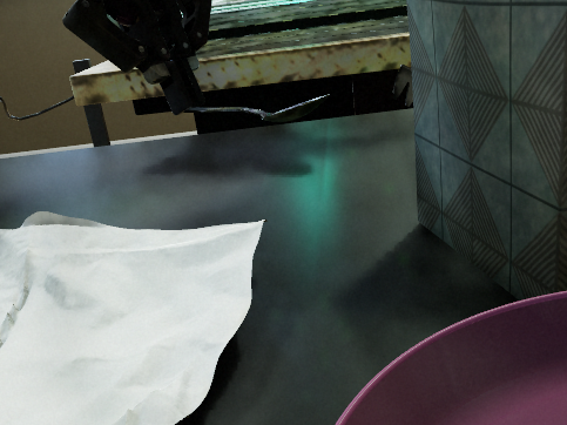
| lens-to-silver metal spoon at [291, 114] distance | 422 mm |
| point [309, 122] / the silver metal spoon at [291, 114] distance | 127 mm |
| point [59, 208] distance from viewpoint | 407 mm |
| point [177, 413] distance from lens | 170 mm |
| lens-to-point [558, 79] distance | 182 mm |
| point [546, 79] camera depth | 188 mm |
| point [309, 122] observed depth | 547 mm |
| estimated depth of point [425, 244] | 286 mm |
